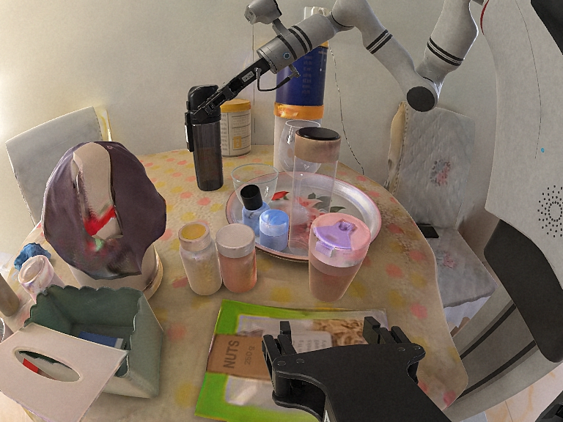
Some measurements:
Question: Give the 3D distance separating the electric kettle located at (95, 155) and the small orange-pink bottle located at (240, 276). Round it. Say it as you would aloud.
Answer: Twenty-four centimetres.

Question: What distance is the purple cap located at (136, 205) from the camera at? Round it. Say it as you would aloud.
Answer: Twenty-six centimetres.

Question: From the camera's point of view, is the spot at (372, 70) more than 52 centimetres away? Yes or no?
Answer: Yes.

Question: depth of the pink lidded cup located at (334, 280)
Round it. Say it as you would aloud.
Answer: Twenty-nine centimetres.

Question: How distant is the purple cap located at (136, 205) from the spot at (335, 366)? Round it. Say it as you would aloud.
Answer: Twenty-seven centimetres.

